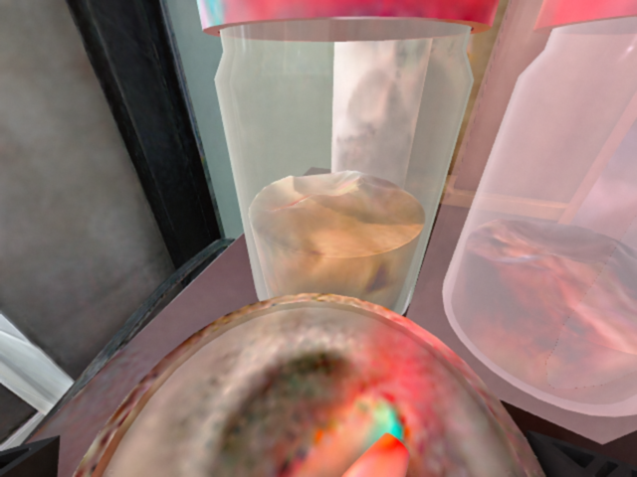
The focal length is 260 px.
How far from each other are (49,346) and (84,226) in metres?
0.13

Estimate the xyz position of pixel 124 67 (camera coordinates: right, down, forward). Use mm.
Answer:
(-197, -175, 266)

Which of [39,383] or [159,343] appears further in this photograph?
[39,383]

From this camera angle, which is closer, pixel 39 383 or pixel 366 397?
pixel 366 397

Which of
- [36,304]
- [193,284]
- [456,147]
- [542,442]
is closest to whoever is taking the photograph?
[542,442]

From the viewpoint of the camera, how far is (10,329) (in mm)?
258

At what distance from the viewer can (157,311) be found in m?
0.40

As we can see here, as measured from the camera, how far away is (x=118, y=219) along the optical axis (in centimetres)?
31.6

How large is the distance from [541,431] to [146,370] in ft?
0.41

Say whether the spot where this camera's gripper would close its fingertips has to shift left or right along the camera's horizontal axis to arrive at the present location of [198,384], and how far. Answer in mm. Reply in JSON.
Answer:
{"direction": "left", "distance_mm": 21}

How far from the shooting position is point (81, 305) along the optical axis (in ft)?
0.97

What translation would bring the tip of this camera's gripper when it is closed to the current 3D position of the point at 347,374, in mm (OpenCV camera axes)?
(11, -20, -7)

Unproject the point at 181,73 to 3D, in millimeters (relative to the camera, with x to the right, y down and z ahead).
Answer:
(-163, -197, 311)

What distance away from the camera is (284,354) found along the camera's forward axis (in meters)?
0.06

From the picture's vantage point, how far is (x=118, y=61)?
260 millimetres

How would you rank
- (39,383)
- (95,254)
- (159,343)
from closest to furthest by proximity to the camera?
(159,343) < (95,254) < (39,383)

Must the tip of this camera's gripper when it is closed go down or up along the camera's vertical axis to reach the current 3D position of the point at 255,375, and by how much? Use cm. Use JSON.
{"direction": "up", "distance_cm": 1.9}

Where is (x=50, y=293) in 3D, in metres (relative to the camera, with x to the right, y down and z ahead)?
(-0.273, 0.056, 0.266)

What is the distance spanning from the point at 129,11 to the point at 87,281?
0.29m

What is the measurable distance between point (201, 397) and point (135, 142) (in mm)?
335

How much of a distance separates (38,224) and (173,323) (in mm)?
253

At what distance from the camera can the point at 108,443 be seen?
1.82 inches

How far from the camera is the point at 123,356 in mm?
95

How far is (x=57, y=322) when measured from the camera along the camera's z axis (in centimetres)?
27.7

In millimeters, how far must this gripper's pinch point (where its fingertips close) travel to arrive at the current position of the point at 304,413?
20

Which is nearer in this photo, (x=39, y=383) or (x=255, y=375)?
(x=255, y=375)

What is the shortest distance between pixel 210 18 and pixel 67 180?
1.017 feet
